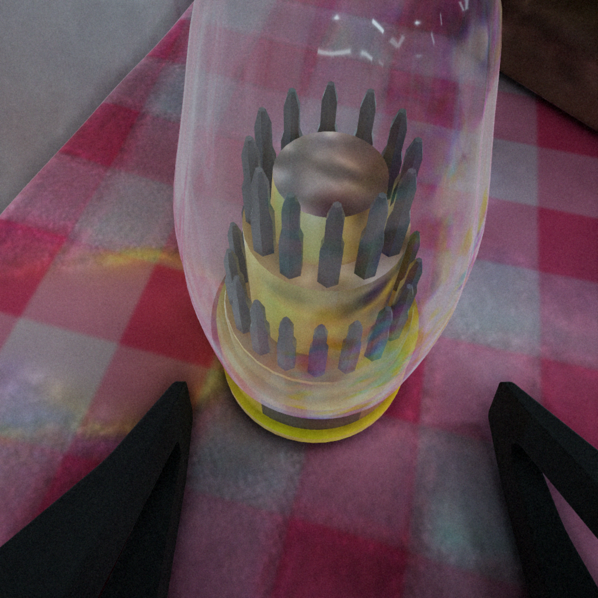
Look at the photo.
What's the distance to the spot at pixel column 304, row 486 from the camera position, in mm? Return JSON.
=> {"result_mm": 128}
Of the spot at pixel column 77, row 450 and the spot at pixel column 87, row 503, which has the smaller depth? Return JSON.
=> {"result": "spot at pixel column 87, row 503"}
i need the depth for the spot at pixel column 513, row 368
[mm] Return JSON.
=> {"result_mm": 145}
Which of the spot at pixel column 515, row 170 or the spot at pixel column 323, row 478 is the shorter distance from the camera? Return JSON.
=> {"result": "spot at pixel column 323, row 478"}
